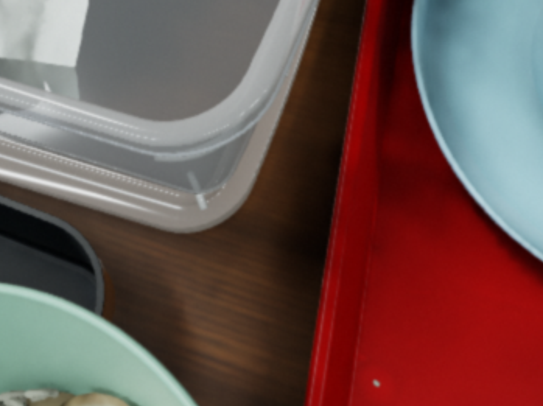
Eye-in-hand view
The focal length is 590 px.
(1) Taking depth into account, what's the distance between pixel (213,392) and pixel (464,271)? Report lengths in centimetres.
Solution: Roughly 9.7cm.
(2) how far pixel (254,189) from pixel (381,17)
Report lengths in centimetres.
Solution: It comes to 7.8cm.
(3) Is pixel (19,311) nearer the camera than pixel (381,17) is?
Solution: Yes
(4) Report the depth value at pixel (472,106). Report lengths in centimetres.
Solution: The camera is 22.3cm from pixel (472,106).
